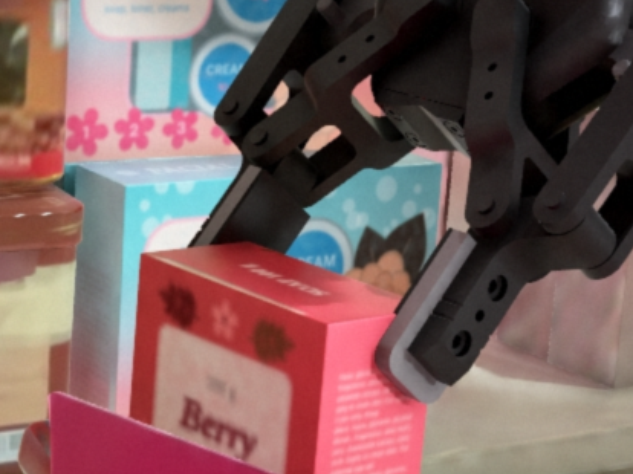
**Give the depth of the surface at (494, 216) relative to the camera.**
51.8 centimeters

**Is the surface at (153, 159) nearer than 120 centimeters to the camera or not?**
Yes

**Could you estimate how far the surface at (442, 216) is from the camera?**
101.3 centimeters

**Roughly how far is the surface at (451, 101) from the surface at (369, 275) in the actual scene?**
28.6 centimeters

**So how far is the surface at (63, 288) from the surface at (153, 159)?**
7.5 centimeters

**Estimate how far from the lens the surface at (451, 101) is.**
55.2 centimeters

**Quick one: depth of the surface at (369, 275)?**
83.4 centimeters

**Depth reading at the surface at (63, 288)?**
75.9 centimeters

